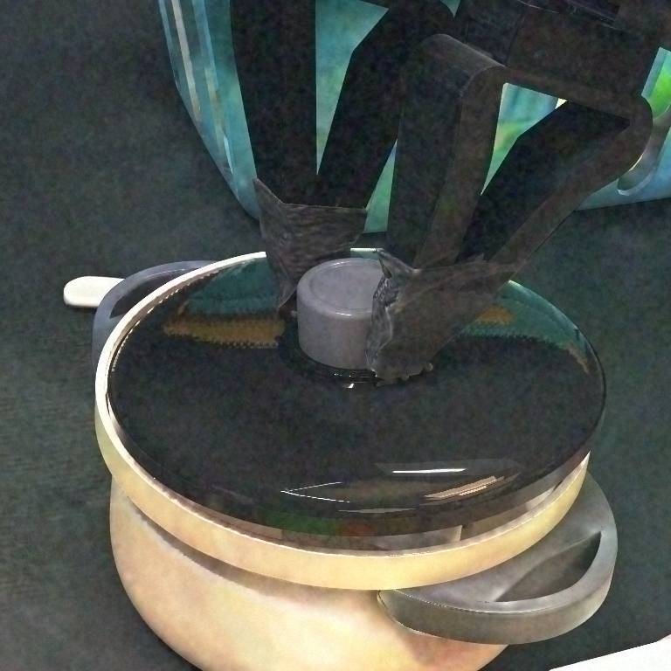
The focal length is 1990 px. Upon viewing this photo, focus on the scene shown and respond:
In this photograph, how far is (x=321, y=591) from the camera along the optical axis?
428 mm

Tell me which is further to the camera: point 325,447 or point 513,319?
point 513,319

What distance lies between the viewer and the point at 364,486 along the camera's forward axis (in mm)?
408

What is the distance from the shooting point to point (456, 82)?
382mm

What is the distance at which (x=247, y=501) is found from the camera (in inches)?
16.16

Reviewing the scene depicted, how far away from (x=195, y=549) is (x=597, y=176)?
118mm

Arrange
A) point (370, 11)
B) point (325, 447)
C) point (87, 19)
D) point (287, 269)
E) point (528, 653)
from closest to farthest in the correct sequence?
1. point (325, 447)
2. point (287, 269)
3. point (528, 653)
4. point (370, 11)
5. point (87, 19)

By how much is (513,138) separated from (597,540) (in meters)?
0.184

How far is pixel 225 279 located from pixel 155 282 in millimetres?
36

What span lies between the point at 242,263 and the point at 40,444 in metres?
0.081

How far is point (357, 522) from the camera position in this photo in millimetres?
406

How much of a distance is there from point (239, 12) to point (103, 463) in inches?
5.55

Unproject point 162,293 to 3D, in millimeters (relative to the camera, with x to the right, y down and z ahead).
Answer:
(-42, -10, 486)

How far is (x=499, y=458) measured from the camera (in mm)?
417

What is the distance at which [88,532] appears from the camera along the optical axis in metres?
0.499

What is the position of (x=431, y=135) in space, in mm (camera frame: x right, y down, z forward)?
(19, -39, 393)

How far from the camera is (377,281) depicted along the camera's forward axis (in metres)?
0.440

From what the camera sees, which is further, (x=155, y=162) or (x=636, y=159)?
(x=155, y=162)

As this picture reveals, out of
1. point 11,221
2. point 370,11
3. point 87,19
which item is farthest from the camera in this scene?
point 87,19

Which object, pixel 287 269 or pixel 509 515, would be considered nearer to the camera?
pixel 287 269

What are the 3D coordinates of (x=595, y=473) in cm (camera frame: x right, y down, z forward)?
(7.0, 3.7, 53.6)

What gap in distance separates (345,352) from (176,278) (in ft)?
0.238

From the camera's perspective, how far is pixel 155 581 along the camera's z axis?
17.73 inches
